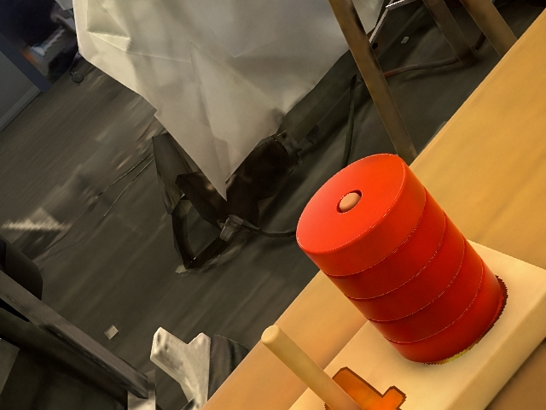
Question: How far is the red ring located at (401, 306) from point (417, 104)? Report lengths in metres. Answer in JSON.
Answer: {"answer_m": 1.828}

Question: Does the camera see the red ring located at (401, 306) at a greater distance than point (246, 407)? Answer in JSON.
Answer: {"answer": false}

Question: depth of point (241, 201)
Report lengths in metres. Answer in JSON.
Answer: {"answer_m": 2.081}

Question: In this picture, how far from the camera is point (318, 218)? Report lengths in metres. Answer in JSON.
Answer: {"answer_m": 0.234}

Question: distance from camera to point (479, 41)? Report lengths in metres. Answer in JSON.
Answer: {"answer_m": 1.961}

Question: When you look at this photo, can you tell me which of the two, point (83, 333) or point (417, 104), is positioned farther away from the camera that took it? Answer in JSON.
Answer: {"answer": "point (417, 104)"}

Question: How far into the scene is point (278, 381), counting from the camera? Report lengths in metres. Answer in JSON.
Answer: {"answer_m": 0.302}

